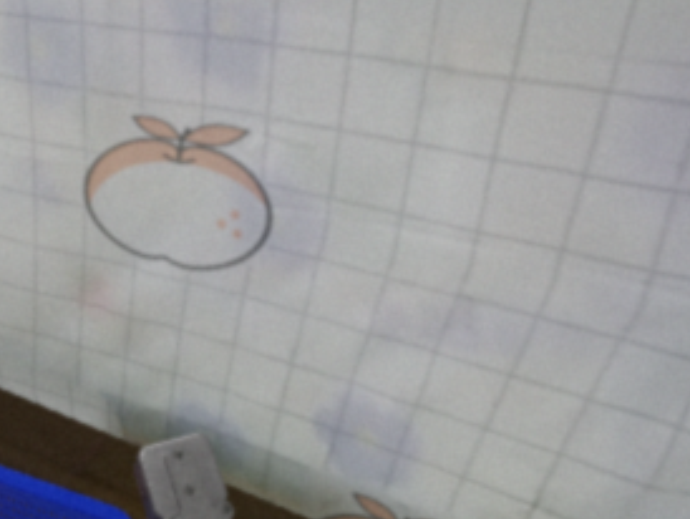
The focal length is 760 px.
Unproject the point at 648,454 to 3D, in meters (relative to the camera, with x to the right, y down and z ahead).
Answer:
(0.265, 0.178, 0.781)

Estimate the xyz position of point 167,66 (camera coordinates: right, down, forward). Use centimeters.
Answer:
(-17.9, -19.3, 73.5)

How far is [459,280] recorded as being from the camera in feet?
2.485

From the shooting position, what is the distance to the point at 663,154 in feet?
2.185

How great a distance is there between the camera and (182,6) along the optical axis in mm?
703

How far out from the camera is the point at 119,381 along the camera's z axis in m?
0.955

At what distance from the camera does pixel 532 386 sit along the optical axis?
0.784 metres

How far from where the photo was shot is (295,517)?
2.787 ft

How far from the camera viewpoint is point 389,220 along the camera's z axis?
751 mm

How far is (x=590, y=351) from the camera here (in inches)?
29.63

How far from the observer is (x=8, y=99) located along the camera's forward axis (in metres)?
0.795
